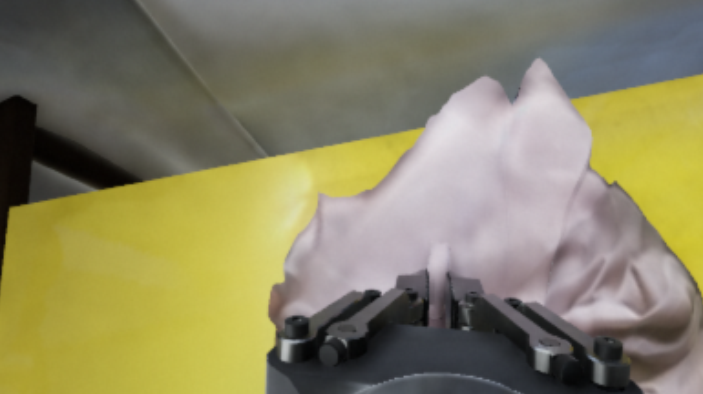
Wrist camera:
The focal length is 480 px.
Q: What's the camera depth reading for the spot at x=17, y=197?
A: The depth at the spot at x=17, y=197 is 18.3 inches.
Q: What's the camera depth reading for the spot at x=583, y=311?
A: The depth at the spot at x=583, y=311 is 9.6 inches.
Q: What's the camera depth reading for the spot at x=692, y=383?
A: The depth at the spot at x=692, y=383 is 10.5 inches.
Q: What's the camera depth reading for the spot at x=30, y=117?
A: The depth at the spot at x=30, y=117 is 19.5 inches.
